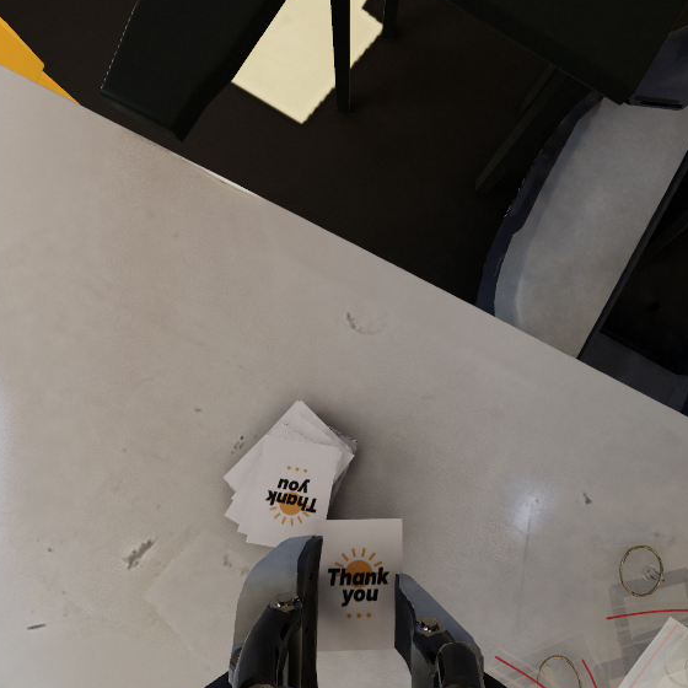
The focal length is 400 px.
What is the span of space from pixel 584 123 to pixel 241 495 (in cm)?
75.7

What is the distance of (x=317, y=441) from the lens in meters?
0.195

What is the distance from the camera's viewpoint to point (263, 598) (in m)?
0.122

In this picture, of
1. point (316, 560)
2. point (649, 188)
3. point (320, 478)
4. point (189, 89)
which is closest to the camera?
point (316, 560)

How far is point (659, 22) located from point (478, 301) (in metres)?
0.472

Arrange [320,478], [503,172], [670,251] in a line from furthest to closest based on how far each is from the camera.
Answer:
1. [503,172]
2. [670,251]
3. [320,478]

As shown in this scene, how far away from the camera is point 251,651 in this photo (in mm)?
95

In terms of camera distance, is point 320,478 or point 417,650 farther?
point 320,478

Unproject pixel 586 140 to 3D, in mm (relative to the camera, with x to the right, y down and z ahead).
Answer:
(384, -321, 614)

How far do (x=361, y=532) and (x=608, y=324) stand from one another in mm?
767

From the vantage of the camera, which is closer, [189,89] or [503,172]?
[189,89]

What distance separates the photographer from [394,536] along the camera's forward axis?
16.2 centimetres

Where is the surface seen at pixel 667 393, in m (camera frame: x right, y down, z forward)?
(0.602, 0.093, 0.714)

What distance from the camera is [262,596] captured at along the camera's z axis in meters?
0.122

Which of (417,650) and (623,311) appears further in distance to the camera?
(623,311)

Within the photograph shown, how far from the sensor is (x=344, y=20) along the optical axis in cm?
68.5

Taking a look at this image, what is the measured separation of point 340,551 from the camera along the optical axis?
162 mm

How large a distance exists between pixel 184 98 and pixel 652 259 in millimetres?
742

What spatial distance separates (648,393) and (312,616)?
81.2 cm

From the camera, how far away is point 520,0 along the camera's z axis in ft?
1.181

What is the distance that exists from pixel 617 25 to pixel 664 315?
0.514 metres

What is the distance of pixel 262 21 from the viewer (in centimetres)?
37.8

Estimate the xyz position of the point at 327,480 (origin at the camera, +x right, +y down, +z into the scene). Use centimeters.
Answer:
(-0.8, 6.6, 19.2)
